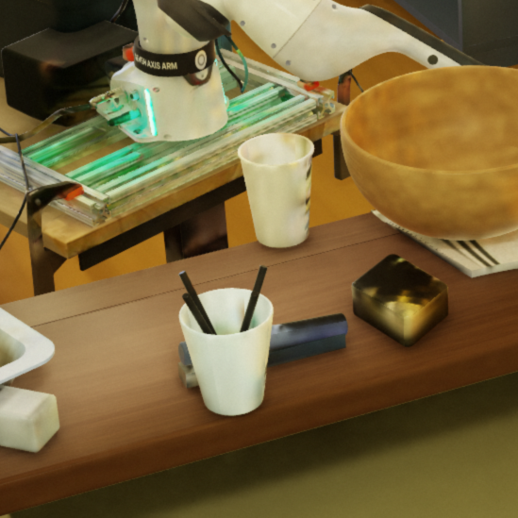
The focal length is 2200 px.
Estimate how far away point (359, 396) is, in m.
2.261
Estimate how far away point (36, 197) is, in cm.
325.3
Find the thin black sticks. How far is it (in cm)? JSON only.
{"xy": [201, 313], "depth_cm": 220.4}
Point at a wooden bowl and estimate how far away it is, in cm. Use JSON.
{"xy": [406, 135], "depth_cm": 259.6}
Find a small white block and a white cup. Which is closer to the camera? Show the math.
Small white block: pixel (11, 413), depth ≈ 216.7 cm
White cup: pixel (284, 208), depth ≈ 248.7 cm
Comparison: 216.7 < 248.7
Closer to the camera: small white block
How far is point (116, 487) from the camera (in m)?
2.387
